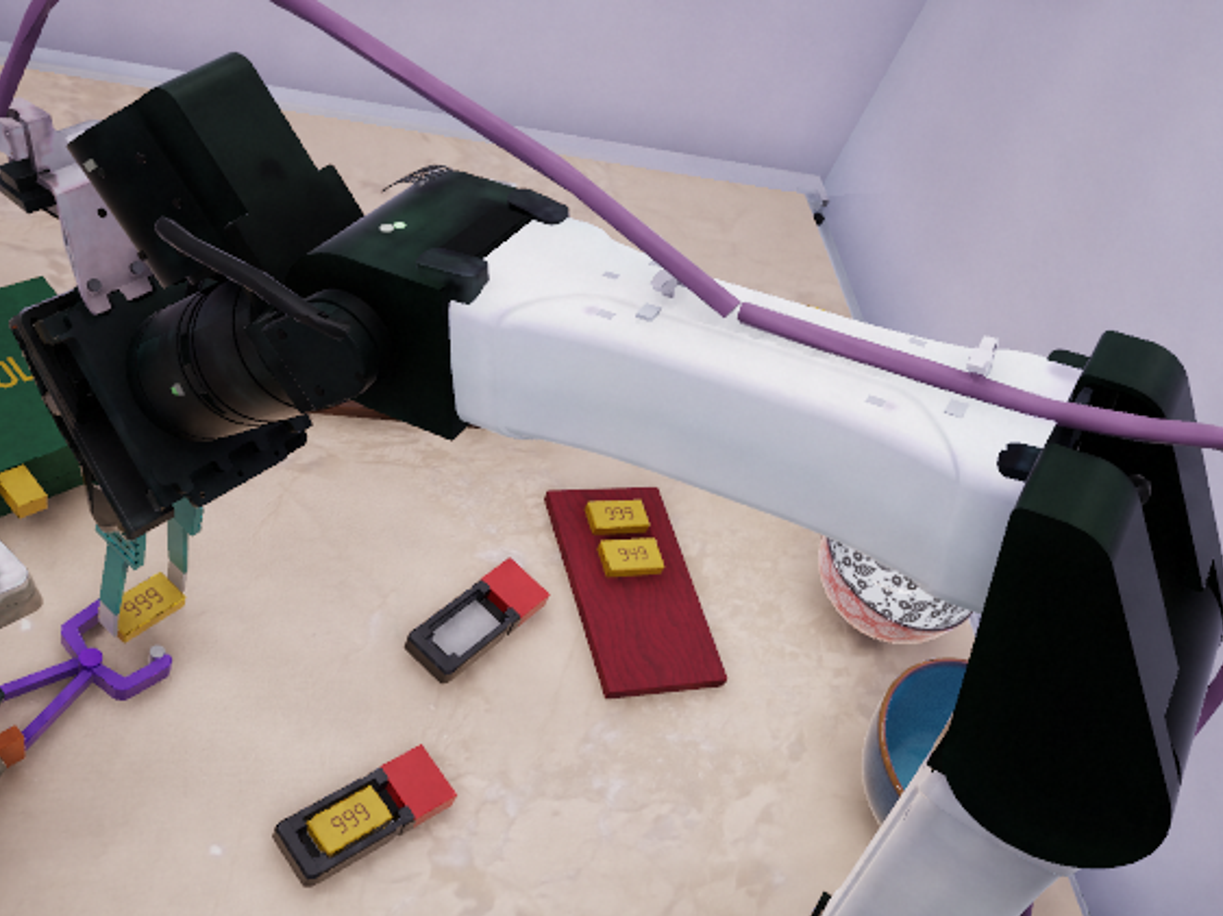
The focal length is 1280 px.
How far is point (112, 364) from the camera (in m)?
0.515
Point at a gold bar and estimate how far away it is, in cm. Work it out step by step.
Pixel: (342, 821)
Edge pixels: (314, 841), (382, 802)
Size in the image = sqrt((382 - 314)^2 + (841 - 802)^2) = 78 px
Physical size: about 4.1 cm
Depth = focal length * physical size / size in the image = 1280 * 4.1 / 78 = 67.3 cm
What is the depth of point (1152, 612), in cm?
33.3
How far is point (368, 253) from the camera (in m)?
0.395
